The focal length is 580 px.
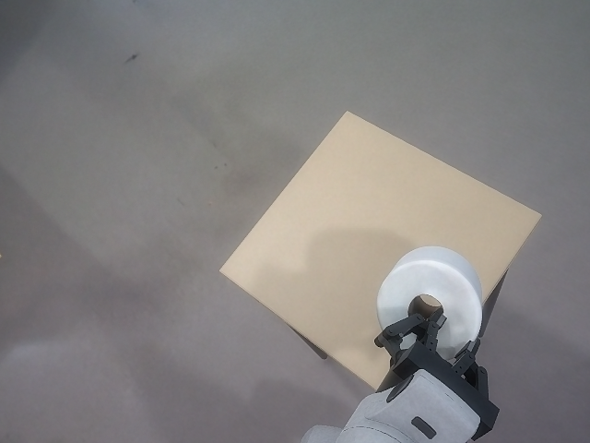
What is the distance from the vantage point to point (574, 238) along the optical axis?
1615mm

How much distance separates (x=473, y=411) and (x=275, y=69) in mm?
1757

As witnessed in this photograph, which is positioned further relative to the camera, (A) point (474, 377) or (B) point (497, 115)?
(B) point (497, 115)

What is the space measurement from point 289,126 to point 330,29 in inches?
16.42

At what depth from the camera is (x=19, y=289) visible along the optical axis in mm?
1945

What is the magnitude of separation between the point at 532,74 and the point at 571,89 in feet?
0.41

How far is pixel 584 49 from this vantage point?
6.027 feet

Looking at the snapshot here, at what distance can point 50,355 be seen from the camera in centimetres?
182.5

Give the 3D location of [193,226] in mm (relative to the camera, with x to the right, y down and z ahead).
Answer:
(-334, 17, 1894)

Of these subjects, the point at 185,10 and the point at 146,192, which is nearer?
the point at 146,192

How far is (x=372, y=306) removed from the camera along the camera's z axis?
0.85 m

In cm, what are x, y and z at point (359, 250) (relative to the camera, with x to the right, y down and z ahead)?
(9.8, 4.5, 88.8)

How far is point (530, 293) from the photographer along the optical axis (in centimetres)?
158.4

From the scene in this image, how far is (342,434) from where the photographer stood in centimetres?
50.5

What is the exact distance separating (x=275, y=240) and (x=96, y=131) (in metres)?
1.45

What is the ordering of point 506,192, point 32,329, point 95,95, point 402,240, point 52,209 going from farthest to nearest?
point 95,95 → point 52,209 → point 32,329 → point 506,192 → point 402,240

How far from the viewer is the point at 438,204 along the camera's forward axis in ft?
2.92

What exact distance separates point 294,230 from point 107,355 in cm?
110.9

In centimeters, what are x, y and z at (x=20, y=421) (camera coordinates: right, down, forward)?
(-83.5, 60.8, 176.1)

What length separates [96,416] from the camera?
1.71 meters

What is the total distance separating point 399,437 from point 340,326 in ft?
1.21

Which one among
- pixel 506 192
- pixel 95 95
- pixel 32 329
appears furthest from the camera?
pixel 95 95

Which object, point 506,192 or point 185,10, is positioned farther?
point 185,10
